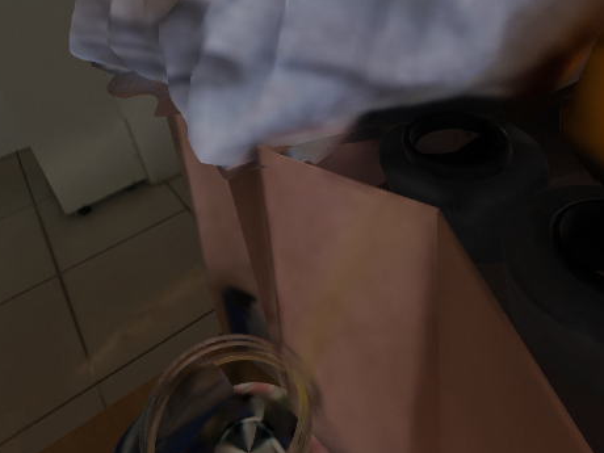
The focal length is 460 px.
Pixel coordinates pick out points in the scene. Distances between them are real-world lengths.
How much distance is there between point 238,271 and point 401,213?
0.669 ft

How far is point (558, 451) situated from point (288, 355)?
0.13m

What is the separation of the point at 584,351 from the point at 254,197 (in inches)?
4.62

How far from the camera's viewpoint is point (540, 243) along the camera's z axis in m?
0.11

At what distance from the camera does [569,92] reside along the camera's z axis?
0.16m

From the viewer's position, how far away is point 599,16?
140 mm

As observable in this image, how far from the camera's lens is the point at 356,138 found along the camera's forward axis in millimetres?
148

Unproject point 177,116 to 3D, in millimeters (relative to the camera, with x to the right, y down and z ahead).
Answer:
(-73, -66, 257)

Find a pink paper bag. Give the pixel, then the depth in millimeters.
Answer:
[390,338], 151 millimeters

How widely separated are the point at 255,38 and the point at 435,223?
69mm

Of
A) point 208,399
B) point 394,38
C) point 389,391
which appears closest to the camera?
point 394,38

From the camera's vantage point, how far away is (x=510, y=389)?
99 millimetres

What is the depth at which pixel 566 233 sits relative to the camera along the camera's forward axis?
0.372 feet

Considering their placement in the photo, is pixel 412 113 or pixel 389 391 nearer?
pixel 412 113

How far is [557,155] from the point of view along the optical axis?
0.17m

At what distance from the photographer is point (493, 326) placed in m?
0.10

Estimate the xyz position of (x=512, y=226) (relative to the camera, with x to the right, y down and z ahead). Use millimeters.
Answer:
(49, -1, 111)

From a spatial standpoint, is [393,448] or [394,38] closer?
[394,38]
